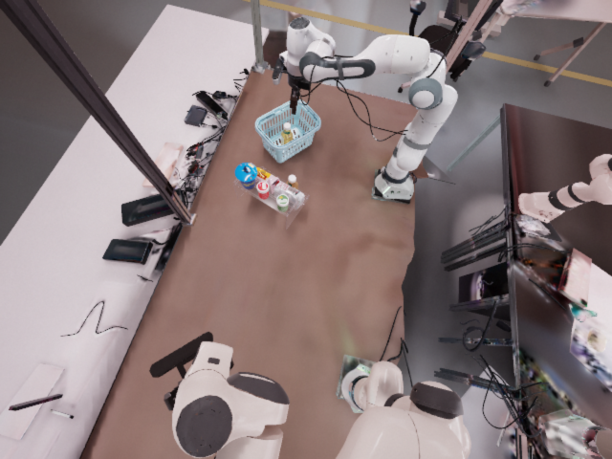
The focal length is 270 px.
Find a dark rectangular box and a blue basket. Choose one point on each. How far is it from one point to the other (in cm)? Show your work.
Dark rectangular box: at (192, 116), depth ≈ 162.2 cm
Blue basket: at (271, 115), depth ≈ 146.6 cm
Gap in the image plane ≈ 49.0 cm
Depth gap = 162.2 − 146.6 = 15.6 cm
Total distance = √(gap in the image plane² + depth gap²) = √(49.0² + 15.6²) = 51.4 cm
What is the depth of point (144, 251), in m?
1.288
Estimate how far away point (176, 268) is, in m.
1.306
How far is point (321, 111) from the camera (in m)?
1.732
